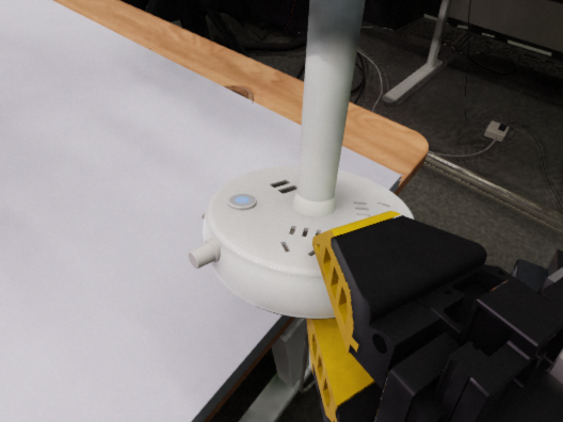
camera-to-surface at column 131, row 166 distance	375 mm.
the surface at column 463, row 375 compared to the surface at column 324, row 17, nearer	The surface at column 463, row 375.
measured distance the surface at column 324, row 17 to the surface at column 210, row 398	224 mm.
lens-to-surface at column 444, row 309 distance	109 mm.
